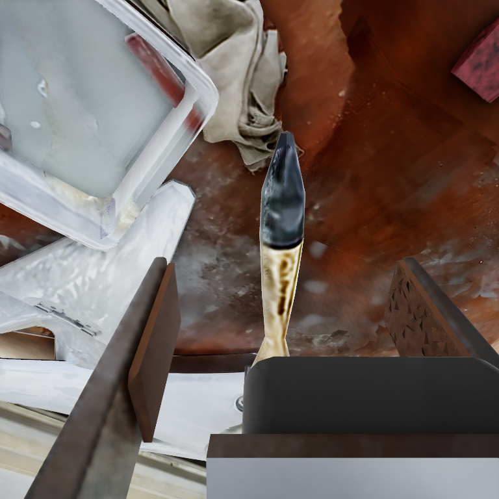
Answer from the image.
**Question:** Compute the left/right, up/down and forward/back components of the move to point 191,73, in the hand frame. Use m. Use a full sentence.
**Answer:** For the jaws to reach point 191,73, they need to travel 0.048m to the left, 0.056m up and 0.156m forward.

**Question:** Check whether point 127,210 lies right of the TCP. Yes or no?
**Answer:** no

**Question:** what's the forward distance to the paint brush from the fingertips along the approach axis
Use m. Use a full sentence.
**Answer:** The approach-axis offset between the TCP and the paint brush is 0.022m.

